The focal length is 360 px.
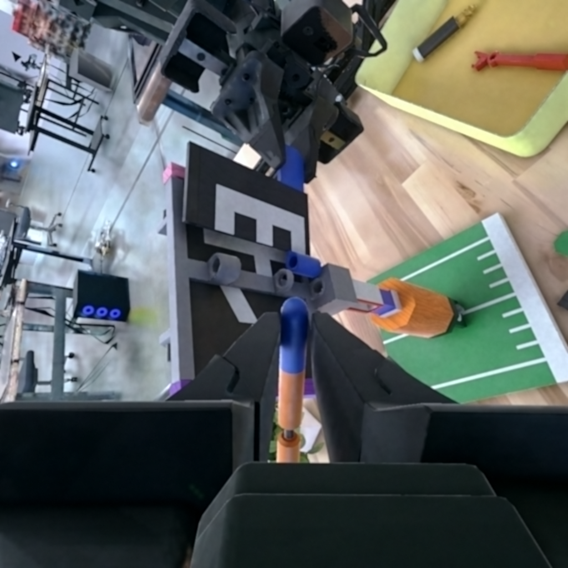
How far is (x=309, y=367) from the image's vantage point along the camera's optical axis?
234mm

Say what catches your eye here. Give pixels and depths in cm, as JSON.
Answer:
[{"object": "rod", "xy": [298, 324], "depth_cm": 10.6}, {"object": "black cylinder", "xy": [424, 52], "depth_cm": 47.7}]

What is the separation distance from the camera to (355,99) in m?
0.578

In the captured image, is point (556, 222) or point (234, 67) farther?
point (556, 222)

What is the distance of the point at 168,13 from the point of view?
0.390 meters

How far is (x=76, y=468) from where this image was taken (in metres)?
0.039

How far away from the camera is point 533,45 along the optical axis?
1.282 feet

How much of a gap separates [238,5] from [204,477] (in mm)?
396

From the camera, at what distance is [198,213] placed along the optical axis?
0.682ft

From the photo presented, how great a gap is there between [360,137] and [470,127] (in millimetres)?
210

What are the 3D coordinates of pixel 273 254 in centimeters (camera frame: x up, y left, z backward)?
(2.1, 0.8, -25.7)

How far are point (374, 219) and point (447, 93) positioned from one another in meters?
0.176

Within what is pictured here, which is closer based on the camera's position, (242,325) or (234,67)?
(242,325)

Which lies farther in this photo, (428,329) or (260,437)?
(428,329)

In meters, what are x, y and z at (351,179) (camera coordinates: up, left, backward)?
(0.158, -0.102, -0.554)

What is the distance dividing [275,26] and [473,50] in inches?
11.04

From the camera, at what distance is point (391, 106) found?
52.2 centimetres

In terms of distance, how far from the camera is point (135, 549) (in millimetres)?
37
